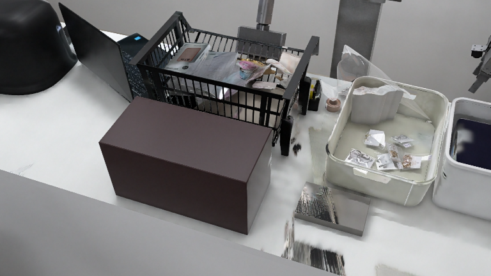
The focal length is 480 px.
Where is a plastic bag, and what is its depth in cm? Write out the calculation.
Position in the image: (371, 107)
Edge pixels: (353, 123), (390, 78)
Span in the image = sqrt((390 - 353)^2 + (123 - 78)^2) = 58 px
Physical span ≈ 16.8 cm
Distance = focal length * physical span / span in the image = 480 * 16.8 / 58 = 139.0 cm
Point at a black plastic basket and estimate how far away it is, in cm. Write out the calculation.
Position in the image: (149, 47)
Edge pixels: (154, 34), (308, 99)
Span in the image = sqrt((308 - 154)^2 + (99 - 34)^2) = 167 px
Physical span ≈ 48.6 cm
Distance = focal length * physical span / span in the image = 480 * 48.6 / 167 = 139.7 cm
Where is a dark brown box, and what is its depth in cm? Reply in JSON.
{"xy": [224, 184], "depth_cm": 106.8}
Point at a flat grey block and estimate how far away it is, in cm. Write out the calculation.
Position in the image: (349, 206)
Edge pixels: (299, 198), (366, 217)
Span in the image = sqrt((366 - 299)^2 + (217 - 198)^2) = 70 px
Physical span ≈ 17.2 cm
Distance = focal length * physical span / span in the image = 480 * 17.2 / 70 = 117.9 cm
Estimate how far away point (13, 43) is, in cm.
146.1
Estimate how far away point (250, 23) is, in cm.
338.9
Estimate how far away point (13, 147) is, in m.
1.407
